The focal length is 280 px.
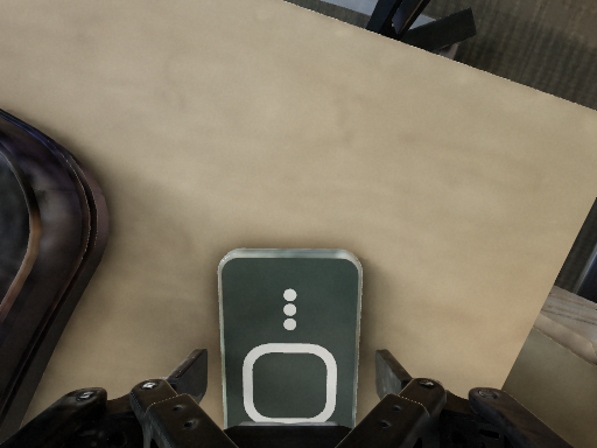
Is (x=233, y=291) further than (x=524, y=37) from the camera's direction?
No

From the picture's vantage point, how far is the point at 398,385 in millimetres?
110

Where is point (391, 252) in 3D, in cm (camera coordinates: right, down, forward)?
(5.0, 1.5, 14.7)

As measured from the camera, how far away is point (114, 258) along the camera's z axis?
148mm

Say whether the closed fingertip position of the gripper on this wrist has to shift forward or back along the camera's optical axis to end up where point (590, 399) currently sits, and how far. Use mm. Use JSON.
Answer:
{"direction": "forward", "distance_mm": 145}

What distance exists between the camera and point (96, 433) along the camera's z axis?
0.288 feet

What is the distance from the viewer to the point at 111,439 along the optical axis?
0.09 metres

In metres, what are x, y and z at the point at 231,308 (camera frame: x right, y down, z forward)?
(-0.034, 0.043, 0.141)

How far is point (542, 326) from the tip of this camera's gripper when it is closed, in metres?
0.41

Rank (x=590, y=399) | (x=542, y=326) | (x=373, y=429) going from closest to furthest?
(x=373, y=429), (x=590, y=399), (x=542, y=326)

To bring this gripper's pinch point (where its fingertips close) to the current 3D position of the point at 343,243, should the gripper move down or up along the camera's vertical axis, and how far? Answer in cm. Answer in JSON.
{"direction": "up", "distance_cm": 6.5}

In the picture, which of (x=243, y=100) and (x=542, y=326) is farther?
(x=542, y=326)

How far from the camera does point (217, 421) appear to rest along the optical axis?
0.540 ft

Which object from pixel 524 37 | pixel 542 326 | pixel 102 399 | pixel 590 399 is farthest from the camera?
pixel 524 37

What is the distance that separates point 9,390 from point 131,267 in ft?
0.26

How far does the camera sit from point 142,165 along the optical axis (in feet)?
0.46

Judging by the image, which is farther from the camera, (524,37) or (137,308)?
(524,37)

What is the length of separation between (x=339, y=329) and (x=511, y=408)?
7.3 cm

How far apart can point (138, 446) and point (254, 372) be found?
0.06m

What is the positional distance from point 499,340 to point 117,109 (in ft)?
0.78

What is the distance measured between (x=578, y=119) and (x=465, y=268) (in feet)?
0.30

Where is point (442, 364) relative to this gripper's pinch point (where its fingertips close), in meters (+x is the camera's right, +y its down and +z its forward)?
(0.086, 0.006, 0.003)

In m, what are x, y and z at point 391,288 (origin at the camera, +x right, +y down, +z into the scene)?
(0.051, 0.035, 0.151)

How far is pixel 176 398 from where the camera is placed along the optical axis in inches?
3.21

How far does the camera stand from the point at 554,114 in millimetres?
136

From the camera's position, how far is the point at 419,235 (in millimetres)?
146

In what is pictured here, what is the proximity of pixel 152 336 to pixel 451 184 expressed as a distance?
0.18 metres
